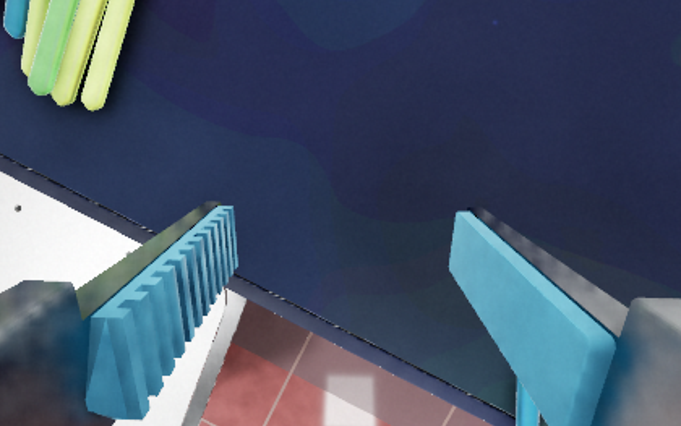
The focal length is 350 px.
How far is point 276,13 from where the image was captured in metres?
0.213

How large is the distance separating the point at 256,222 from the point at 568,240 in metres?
0.188

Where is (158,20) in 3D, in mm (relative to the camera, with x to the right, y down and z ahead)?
(-114, -120, 217)

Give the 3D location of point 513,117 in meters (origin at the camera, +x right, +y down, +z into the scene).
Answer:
(0.100, -0.056, 0.211)

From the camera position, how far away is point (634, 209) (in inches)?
8.29

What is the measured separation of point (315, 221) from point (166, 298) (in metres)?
0.167

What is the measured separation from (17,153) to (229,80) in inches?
5.97

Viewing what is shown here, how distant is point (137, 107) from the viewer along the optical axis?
221mm

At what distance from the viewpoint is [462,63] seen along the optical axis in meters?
0.210

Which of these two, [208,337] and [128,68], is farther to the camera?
[208,337]

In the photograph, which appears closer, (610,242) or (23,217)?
(610,242)

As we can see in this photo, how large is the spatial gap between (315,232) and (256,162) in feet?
0.187

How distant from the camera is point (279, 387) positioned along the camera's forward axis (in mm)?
958

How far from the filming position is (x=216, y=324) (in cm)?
53.6

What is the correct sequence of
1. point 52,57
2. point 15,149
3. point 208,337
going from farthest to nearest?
point 208,337 > point 15,149 > point 52,57

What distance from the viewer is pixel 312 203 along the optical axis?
219 mm

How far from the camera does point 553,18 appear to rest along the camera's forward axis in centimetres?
20.6
